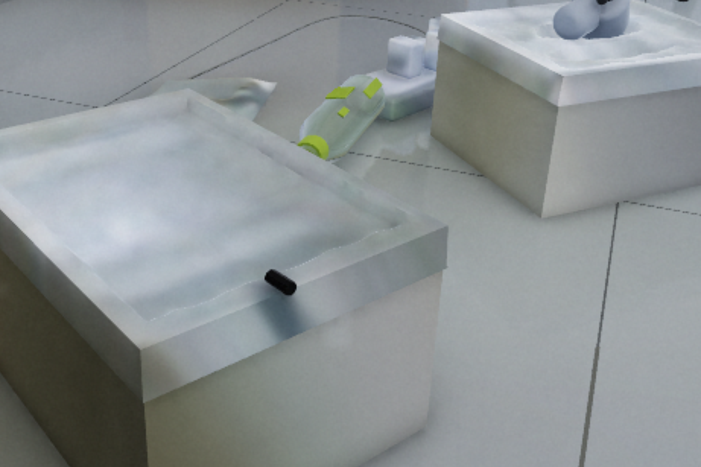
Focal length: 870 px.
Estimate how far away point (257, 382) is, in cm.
44.4
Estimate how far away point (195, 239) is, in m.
0.494
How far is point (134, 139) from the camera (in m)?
0.622
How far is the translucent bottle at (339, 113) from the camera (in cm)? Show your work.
Actual size ≈ 5.5 cm
Edges: (325, 102), (363, 133)
Apparent size = √((363 - 325)² + (133 - 102)²) = 49 px
Depth = focal length × actual size / apparent size = 870 × 5.5 / 49 = 97.7 cm
